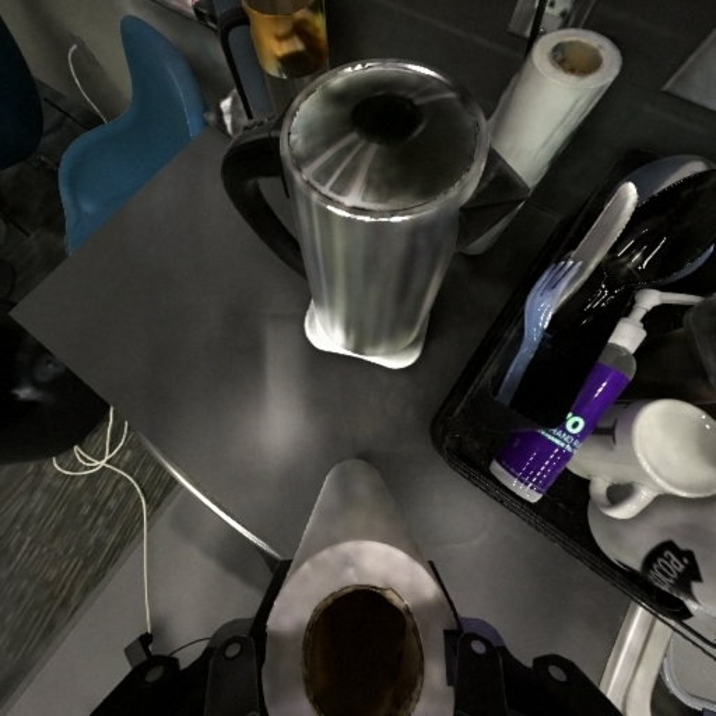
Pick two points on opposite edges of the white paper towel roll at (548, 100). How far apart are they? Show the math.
Actual size ~ 7.6 cm
Edge pixels: (514, 75), (581, 124)
Apparent size = sqrt((581 - 514)**2 + (124 - 75)**2) = 83 px
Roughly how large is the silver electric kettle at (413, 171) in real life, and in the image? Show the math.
Actual size ~ 22.2 cm
Edge pixels: (286, 264), (485, 120)
Apparent size = sqrt((485 - 286)**2 + (264 - 120)**2) = 246 px
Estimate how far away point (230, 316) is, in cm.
37.9
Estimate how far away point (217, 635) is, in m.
0.085
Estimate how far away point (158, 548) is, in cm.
107.6
